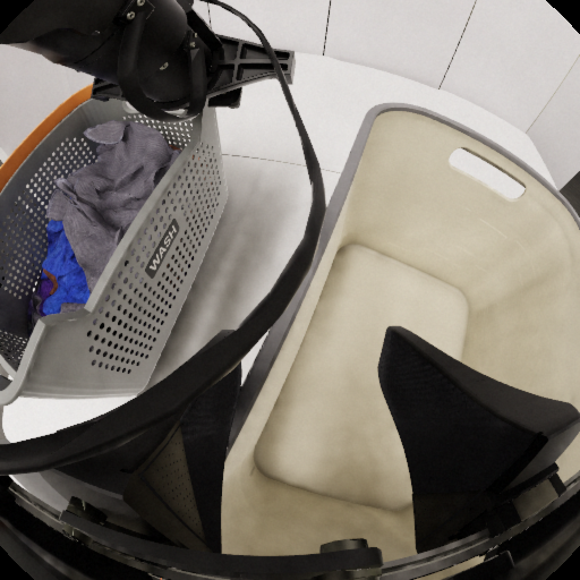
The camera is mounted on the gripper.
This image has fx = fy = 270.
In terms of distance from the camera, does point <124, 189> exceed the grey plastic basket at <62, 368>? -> Yes
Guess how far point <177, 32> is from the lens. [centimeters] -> 7.7
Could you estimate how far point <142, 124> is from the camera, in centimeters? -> 28.8
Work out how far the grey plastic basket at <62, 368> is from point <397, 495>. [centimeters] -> 36.5
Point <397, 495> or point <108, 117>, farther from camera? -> point <108, 117>
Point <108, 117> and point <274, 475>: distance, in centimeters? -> 53.6
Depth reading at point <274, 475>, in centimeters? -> 24.7
